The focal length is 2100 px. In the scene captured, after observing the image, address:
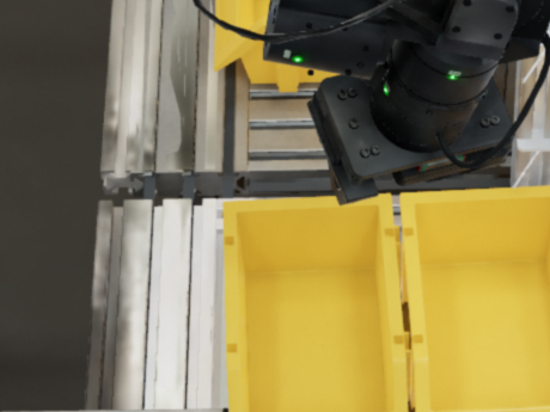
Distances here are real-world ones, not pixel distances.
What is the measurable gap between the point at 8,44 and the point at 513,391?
136.7cm

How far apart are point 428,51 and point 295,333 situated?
444 millimetres

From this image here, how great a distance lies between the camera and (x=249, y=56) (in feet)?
5.331

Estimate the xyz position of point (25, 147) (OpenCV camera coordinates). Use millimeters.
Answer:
(-307, -72, 2594)

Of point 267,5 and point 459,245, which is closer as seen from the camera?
point 459,245

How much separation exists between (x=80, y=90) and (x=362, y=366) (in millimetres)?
1225

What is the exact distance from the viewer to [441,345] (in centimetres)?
149.6

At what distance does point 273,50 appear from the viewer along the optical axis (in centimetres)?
110.9

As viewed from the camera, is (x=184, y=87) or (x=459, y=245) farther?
(x=184, y=87)

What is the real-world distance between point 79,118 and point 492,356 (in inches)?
47.91

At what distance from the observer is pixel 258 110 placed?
5.369 ft

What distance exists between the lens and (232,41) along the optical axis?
161.3 centimetres

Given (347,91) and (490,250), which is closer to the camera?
(347,91)

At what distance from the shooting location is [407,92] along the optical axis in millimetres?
1144

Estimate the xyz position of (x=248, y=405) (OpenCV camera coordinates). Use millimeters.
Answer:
(-19, 138, 1457)

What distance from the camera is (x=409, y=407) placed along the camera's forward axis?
1.470 meters

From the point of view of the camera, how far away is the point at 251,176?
1606 millimetres
